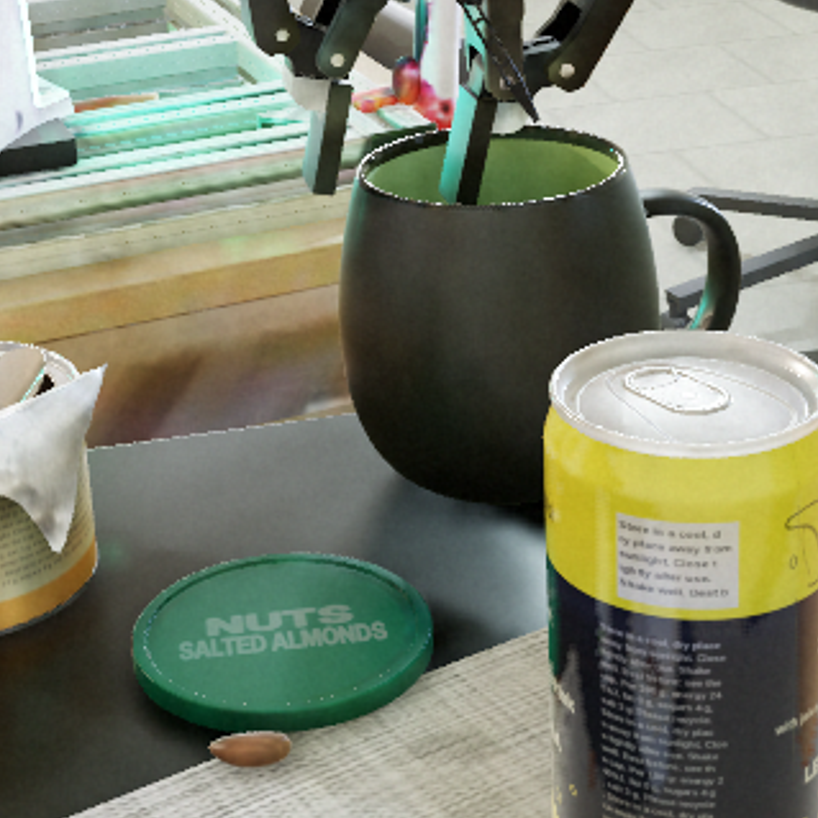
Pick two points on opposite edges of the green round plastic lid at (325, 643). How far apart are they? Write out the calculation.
Real size ≈ 8.7 cm
Opposite edges: (131, 643), (433, 643)
Size in pixels = 433 - 131 = 302 px
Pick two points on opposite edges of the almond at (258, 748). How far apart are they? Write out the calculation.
Real size ≈ 2.2 cm
Opposite edges: (210, 748), (289, 748)
Size in pixels = 289 - 210 = 79 px
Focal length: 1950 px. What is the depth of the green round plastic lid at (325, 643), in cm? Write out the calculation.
Depth = focal length × real size / size in pixels = 1950 × 8.7 / 302 = 56.2 cm
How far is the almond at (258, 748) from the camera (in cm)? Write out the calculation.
Depth = focal length × real size / size in pixels = 1950 × 2.2 / 79 = 54.3 cm
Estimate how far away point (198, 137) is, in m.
1.000
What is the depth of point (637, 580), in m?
0.368
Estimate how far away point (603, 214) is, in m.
0.598
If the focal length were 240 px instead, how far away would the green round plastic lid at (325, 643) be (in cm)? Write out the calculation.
Depth = focal length × real size / size in pixels = 240 × 8.7 / 302 = 6.9 cm
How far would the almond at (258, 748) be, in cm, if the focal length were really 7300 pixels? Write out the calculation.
Depth = focal length × real size / size in pixels = 7300 × 2.2 / 79 = 203.3 cm
